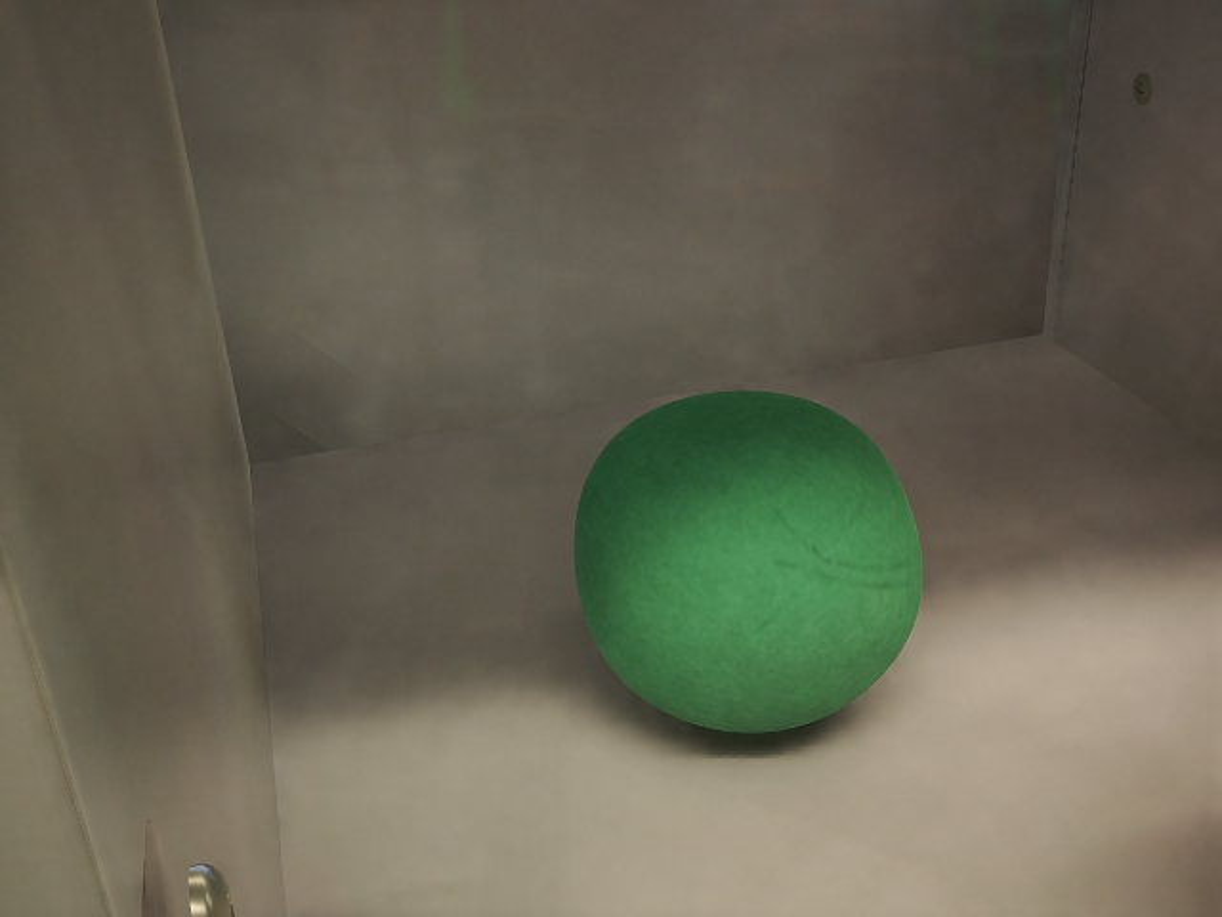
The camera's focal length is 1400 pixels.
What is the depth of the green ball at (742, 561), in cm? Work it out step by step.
Real size ~ 6.0 cm
Edge pixels: (575, 561), (922, 561)
Apparent size = 922 - 575 = 347 px
Distance from the camera = focal length * real size / apparent size = 1400 * 6.0 / 347 = 24.2 cm
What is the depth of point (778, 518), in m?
0.228
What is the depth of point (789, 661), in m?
0.231
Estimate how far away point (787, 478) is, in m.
0.230
